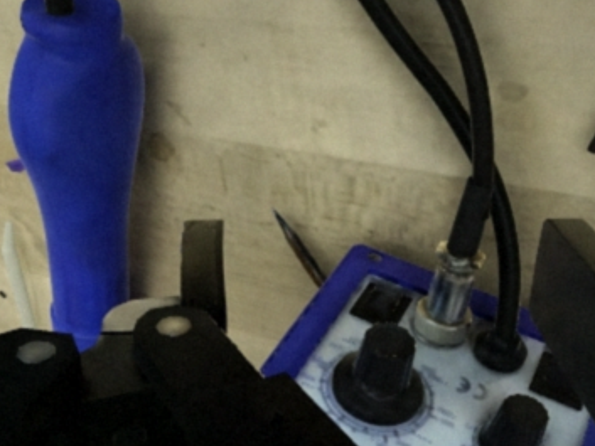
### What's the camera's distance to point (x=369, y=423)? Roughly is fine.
Roughly 25 centimetres.

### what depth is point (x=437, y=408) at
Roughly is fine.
Approximately 25 centimetres.

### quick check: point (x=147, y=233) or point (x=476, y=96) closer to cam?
Point (x=476, y=96), it seems.

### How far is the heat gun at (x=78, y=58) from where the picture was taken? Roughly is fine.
Roughly 27 centimetres from the viewpoint.

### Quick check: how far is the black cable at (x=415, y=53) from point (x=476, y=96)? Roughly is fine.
Around 3 centimetres, point to point.

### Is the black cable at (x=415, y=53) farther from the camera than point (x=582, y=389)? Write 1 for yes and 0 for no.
1

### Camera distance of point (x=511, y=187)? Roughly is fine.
It's roughly 28 centimetres from the lens.

